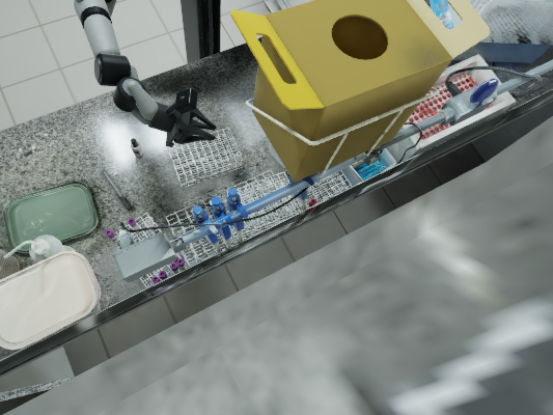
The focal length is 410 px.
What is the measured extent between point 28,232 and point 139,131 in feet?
1.250

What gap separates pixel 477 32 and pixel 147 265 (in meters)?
0.630

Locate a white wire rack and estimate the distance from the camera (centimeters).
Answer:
[178, 161], 110.0 centimeters

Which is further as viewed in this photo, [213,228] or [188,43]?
[188,43]

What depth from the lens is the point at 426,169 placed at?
220.4 centimetres

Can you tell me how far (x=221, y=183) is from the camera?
110.1 cm

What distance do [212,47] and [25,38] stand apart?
4.076 ft

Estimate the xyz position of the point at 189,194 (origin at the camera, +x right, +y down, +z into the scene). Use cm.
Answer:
(-23.2, -3.4, 107.8)

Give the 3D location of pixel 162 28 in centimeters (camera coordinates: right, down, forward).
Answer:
(-64.2, -100.6, 227.3)

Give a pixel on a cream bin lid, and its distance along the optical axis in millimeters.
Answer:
(49, 304), 813 millimeters

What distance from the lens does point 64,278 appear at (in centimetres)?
83.3

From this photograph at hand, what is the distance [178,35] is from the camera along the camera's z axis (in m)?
2.272

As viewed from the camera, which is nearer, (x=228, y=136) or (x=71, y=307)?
(x=71, y=307)

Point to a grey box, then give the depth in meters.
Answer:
(161, 252), 0.707 meters

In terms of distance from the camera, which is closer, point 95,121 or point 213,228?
point 213,228

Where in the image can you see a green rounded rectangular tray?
(25, 222)

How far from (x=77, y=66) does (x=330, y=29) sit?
1.971 meters

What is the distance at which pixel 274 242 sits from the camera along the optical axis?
1.960 metres

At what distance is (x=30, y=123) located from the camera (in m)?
1.082

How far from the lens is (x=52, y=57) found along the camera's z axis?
2123 millimetres

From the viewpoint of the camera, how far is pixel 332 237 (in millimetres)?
2008
